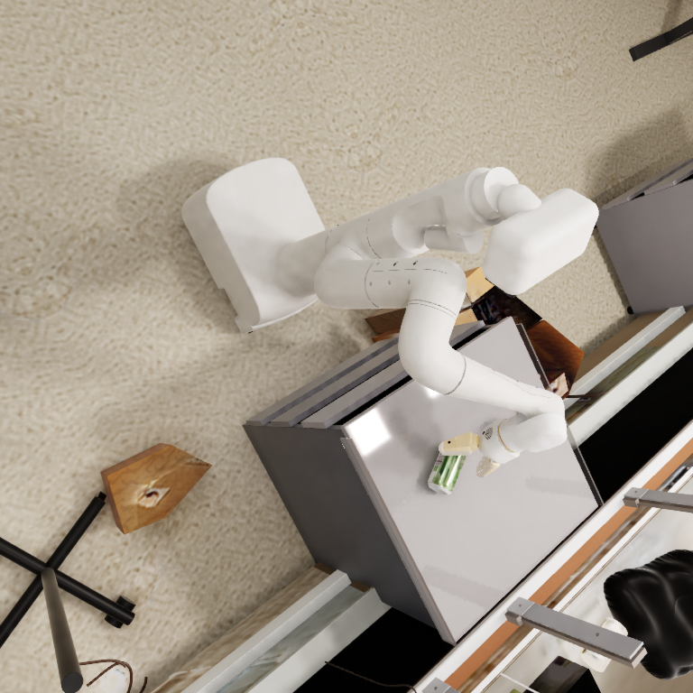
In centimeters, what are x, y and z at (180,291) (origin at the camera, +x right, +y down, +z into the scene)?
(-58.0, -19.1, 224.6)

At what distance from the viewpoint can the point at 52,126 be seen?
210.3 cm

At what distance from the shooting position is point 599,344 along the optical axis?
10.455 ft

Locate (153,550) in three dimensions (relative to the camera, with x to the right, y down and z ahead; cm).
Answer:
(-63.8, 67.7, 212.3)

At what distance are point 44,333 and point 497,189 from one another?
1506 mm

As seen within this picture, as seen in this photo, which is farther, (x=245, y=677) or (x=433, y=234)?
(x=245, y=677)

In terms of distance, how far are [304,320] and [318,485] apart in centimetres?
76.3

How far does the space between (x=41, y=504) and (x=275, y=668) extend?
875mm

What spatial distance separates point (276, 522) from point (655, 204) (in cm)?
215.1

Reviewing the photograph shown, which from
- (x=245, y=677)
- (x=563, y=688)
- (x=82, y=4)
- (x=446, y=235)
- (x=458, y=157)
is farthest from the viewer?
(x=458, y=157)

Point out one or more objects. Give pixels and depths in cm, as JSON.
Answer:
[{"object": "brown block", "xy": [149, 485], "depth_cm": 198.3}, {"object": "stand", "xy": [62, 650], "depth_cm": 124.1}, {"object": "green soda can", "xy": [442, 471], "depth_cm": 158.5}]

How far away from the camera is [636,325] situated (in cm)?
308.3

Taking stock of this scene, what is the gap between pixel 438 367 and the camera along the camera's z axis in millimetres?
1237

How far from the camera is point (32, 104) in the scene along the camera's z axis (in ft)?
6.828

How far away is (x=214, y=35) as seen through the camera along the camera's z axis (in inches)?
94.29

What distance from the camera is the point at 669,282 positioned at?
300.4cm

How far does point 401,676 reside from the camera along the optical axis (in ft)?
5.364
